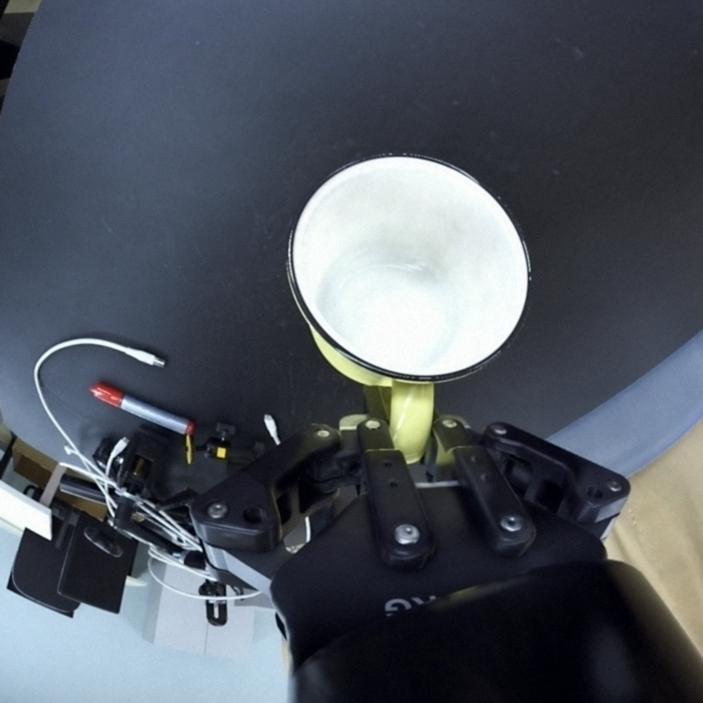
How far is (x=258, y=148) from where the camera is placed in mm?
192

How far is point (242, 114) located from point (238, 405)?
0.927 feet

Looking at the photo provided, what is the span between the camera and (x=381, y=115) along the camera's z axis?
0.180m

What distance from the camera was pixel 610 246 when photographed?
0.231 meters

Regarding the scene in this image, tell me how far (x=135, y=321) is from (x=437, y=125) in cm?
29.3

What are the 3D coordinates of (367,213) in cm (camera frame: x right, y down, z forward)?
(0.8, -6.8, 16.6)

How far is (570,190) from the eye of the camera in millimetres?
204

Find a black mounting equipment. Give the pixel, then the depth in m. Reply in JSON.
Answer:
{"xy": [149, 446], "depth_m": 0.360}

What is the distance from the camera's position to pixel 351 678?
32mm

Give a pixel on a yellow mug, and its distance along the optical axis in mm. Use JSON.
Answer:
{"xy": [409, 225], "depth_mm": 179}

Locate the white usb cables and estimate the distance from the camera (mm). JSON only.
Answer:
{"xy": [138, 354], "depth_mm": 299}

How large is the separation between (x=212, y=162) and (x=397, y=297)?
14.9 centimetres

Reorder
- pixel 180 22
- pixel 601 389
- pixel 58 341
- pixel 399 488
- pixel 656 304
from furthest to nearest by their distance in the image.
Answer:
1. pixel 601 389
2. pixel 58 341
3. pixel 656 304
4. pixel 180 22
5. pixel 399 488

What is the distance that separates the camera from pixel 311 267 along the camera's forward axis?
0.512 ft

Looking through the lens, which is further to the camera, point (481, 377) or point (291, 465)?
point (481, 377)

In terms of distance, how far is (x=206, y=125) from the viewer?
179 mm

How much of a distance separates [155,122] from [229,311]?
0.160m

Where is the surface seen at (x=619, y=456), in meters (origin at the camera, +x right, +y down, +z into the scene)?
(0.409, 0.160, 0.418)

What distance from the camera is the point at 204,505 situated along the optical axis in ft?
0.259

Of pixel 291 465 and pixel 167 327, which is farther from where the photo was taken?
pixel 167 327
